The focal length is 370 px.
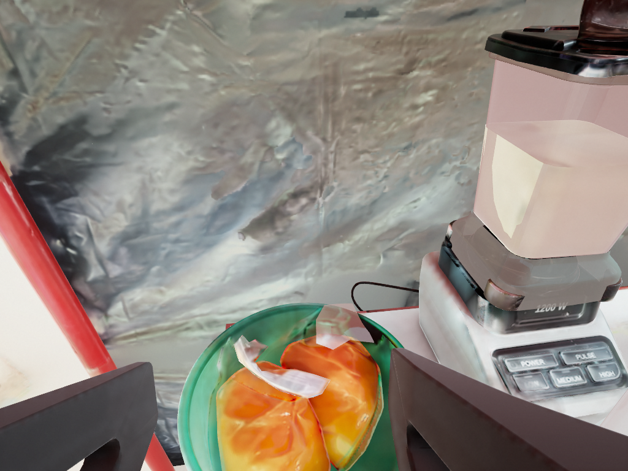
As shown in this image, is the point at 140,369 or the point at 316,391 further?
the point at 316,391

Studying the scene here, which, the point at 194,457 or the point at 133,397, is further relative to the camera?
the point at 194,457

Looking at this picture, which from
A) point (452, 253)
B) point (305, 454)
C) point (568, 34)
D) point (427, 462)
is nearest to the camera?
point (427, 462)

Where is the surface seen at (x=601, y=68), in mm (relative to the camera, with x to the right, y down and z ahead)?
(200, -116, 258)

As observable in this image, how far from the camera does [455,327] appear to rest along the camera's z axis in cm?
45.7

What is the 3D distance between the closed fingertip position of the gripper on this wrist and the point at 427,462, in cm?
3.3

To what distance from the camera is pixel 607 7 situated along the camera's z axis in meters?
0.314

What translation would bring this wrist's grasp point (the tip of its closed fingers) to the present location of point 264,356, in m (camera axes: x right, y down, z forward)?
(-0.061, 0.139, 0.439)

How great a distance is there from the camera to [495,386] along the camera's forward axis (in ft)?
1.307

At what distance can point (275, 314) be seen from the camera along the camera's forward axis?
49.7 centimetres

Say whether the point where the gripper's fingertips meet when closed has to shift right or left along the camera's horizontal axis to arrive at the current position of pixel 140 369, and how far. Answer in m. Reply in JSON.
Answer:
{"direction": "left", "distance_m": 0.024}

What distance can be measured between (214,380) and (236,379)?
31mm

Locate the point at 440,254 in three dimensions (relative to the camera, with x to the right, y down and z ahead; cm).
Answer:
(17.4, 2.6, 50.6)

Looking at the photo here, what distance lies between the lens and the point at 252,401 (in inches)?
16.52

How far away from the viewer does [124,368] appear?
68 millimetres

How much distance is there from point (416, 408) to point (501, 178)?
0.394 m

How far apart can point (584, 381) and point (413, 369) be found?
46.1cm

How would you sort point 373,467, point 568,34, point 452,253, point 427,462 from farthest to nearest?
point 452,253 > point 373,467 > point 568,34 > point 427,462

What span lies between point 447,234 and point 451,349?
0.496ft

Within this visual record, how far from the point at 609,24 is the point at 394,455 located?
18.64 inches

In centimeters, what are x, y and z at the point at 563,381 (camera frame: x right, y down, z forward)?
(26.9, 15.7, 39.9)

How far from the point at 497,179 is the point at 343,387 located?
29.3 cm

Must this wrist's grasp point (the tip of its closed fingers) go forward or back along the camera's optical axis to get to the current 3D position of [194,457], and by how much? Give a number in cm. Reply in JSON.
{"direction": "forward", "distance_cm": 26.4}

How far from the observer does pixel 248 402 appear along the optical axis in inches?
16.54

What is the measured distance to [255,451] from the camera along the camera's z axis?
0.388m

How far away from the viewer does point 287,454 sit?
0.381 metres
